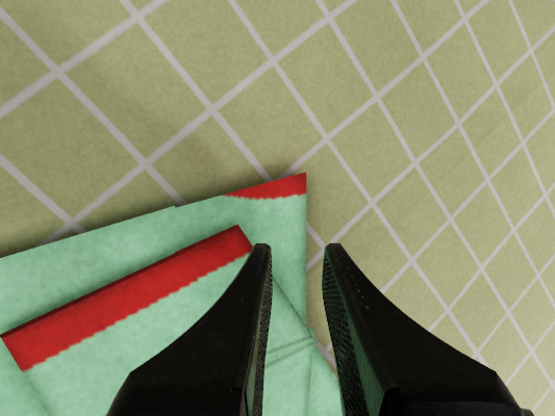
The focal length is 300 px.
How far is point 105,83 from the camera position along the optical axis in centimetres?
12.7

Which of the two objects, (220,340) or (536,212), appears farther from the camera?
(536,212)

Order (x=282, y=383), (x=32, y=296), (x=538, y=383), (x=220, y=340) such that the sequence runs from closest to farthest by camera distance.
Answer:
(x=220, y=340) < (x=32, y=296) < (x=282, y=383) < (x=538, y=383)

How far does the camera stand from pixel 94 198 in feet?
0.428

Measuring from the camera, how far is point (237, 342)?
6.5cm

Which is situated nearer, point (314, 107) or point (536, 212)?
point (314, 107)

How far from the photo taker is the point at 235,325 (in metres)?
0.072

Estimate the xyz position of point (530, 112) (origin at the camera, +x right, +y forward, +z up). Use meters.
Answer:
(0.174, 0.203, 0.065)

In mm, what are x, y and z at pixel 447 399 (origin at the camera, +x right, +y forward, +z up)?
(27, 48, -31)

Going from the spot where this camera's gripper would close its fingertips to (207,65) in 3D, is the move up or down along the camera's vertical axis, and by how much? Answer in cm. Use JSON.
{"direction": "up", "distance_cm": 8.7}

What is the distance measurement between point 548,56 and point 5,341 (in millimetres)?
337

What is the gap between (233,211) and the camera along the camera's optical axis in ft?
0.456

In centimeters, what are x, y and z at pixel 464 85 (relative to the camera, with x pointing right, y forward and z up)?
(11.6, 18.4, 7.6)

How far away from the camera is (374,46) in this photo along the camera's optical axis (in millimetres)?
162

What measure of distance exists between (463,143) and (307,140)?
0.352ft

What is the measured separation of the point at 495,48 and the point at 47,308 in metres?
0.277

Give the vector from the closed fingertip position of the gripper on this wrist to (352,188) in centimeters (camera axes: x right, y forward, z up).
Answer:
(3.4, 4.7, 3.2)

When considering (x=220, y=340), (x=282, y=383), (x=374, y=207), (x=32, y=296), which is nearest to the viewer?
(x=220, y=340)

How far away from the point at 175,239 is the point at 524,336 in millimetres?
266

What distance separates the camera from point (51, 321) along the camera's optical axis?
118 mm

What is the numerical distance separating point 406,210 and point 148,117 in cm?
14.9

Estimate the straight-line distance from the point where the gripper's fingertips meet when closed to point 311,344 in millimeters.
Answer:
60

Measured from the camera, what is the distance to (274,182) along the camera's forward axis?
0.145 meters

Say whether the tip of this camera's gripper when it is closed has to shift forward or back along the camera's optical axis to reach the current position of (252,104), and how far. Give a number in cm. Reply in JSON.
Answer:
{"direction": "forward", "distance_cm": 2.5}

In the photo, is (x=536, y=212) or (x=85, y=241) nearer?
(x=85, y=241)

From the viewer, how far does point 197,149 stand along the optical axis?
141mm
